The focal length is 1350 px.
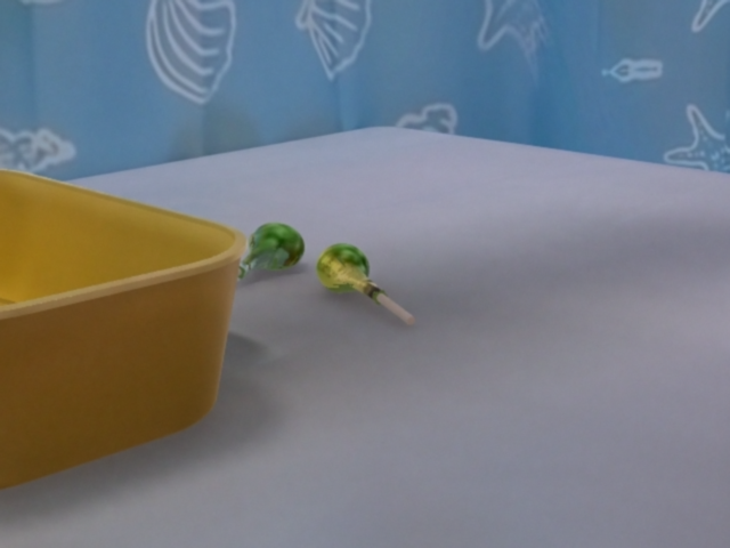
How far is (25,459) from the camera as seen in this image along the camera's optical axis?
454 mm

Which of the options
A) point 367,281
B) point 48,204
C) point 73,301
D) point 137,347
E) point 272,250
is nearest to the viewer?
point 73,301

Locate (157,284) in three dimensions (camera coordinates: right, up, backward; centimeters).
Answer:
(-7.2, -0.4, -46.8)

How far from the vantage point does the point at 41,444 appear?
1.496 feet

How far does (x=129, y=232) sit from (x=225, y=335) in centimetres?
9.2

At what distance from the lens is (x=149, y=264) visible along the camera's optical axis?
0.570 metres

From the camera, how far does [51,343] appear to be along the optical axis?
444mm

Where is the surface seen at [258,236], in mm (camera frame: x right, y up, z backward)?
(-57, 20, -724)

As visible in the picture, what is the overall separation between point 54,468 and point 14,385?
0.130ft

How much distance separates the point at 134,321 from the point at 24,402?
4.7 cm

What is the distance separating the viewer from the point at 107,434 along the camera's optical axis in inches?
18.73

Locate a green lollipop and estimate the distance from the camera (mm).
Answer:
[272, 246], 719 mm

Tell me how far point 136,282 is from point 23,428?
0.200 ft

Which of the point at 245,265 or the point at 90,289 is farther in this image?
the point at 245,265

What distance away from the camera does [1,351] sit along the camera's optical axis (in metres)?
0.432

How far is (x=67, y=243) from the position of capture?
61.3 centimetres

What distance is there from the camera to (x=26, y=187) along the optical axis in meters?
0.636

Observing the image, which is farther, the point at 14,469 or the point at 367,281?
the point at 367,281
